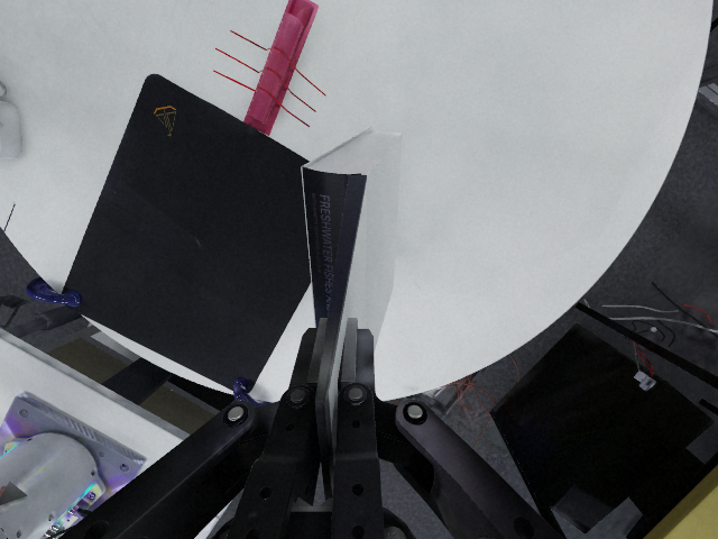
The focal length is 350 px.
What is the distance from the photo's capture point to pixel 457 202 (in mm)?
563

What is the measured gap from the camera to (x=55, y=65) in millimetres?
551

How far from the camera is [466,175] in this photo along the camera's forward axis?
0.553m

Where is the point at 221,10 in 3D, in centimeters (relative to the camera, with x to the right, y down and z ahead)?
(-20.3, -38.4, 52.2)

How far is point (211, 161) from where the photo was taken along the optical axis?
0.567 metres

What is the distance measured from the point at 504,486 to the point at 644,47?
27.05 inches

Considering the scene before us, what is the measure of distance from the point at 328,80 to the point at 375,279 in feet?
1.158

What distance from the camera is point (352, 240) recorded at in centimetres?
17.0

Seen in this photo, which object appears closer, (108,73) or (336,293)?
(336,293)

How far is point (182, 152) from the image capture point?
1.858ft

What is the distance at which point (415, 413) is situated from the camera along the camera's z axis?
105 mm

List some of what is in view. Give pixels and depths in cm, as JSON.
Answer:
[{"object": "black mat", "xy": [191, 230], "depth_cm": 59.3}, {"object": "dark pink tube", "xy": [264, 111], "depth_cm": 52.6}, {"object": "blue clamp", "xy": [34, 290], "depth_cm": 60.6}, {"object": "book", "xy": [355, 186], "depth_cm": 23.7}]

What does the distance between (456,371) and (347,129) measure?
1.501 ft

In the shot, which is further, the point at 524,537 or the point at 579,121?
the point at 579,121

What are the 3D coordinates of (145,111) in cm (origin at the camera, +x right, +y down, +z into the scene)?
(-33.5, -24.7, 55.6)

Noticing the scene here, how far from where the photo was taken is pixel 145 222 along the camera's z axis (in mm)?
594

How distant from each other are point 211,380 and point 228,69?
1.735 feet

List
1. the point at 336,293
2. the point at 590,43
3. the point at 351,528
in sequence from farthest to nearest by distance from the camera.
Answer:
the point at 590,43, the point at 336,293, the point at 351,528
